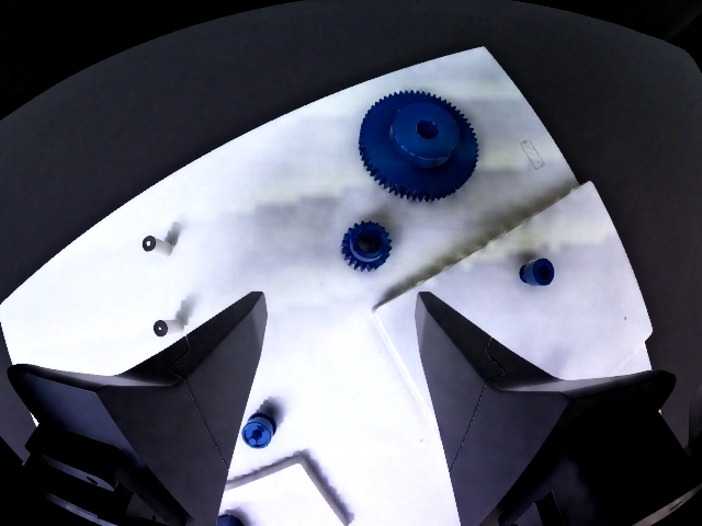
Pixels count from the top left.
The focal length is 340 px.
distance from camera to the large blue gear seen at [402, 148]: 150 mm.
depth at the small blue stepped cylinder seen at [258, 424]: 135 mm.
Euclidean the small blue stepped cylinder seen at [258, 424]–the small blue gear seen at [377, 237]: 99 mm.
